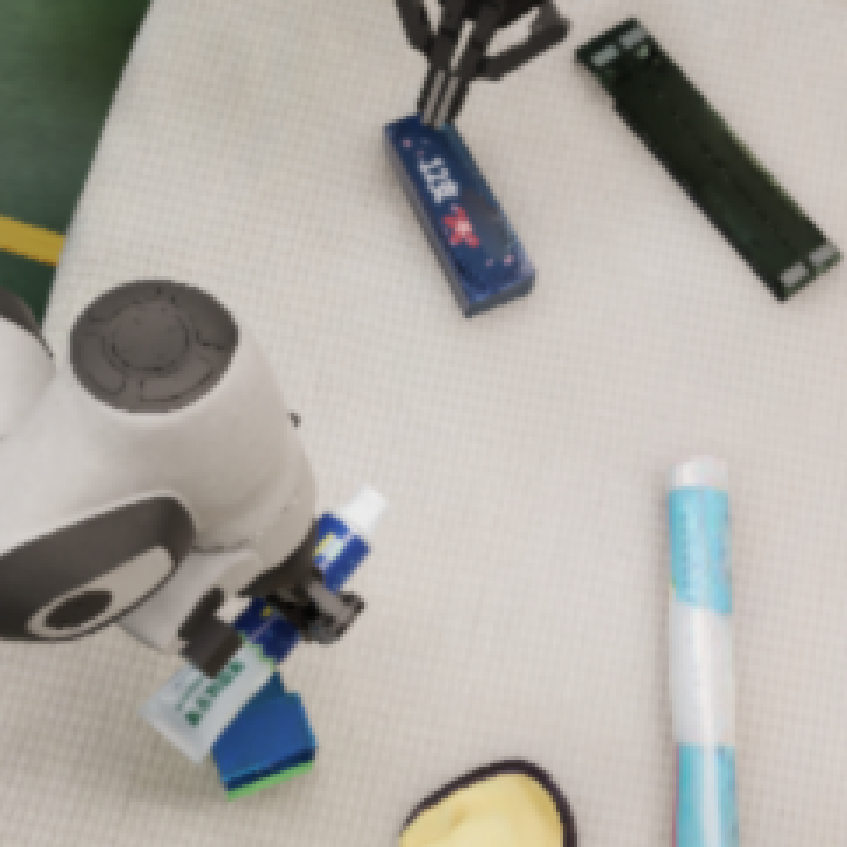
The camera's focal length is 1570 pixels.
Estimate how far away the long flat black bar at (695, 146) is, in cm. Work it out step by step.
Physical size ≈ 26.8 cm
Edge pixels: (598, 35), (811, 279)
Apparent size = sqrt((811 - 598)^2 + (279 - 35)^2) = 324 px
Distance = focal length * physical size / apparent size = 1570 * 26.8 / 324 = 129.9 cm
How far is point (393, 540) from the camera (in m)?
1.17
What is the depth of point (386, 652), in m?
1.14
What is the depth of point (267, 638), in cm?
93.7
